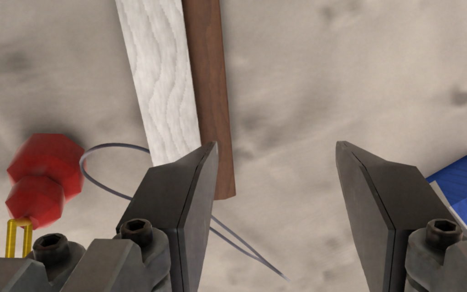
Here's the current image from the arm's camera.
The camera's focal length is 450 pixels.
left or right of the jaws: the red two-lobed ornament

Left

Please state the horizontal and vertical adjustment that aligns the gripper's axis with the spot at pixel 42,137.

Left 9.9 cm, down 1.7 cm

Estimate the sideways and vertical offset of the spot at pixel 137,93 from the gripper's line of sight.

Left 5.0 cm, up 0.9 cm

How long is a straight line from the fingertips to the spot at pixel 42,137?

11.1 cm

